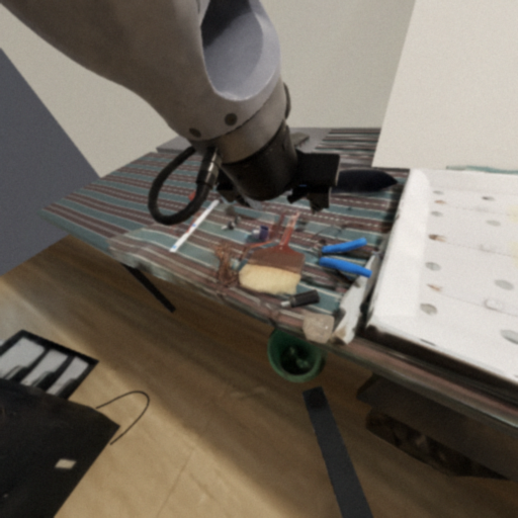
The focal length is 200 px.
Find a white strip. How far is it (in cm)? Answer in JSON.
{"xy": [181, 241], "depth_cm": 46.1}
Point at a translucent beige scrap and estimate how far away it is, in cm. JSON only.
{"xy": [312, 328], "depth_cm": 26.9}
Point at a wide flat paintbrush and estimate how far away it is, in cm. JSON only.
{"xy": [276, 266], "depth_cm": 34.8}
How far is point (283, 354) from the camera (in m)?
1.083
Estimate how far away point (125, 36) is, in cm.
6.5
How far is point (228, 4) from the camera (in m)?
0.112
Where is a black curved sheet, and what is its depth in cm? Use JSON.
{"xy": [366, 176], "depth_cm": 44.8}
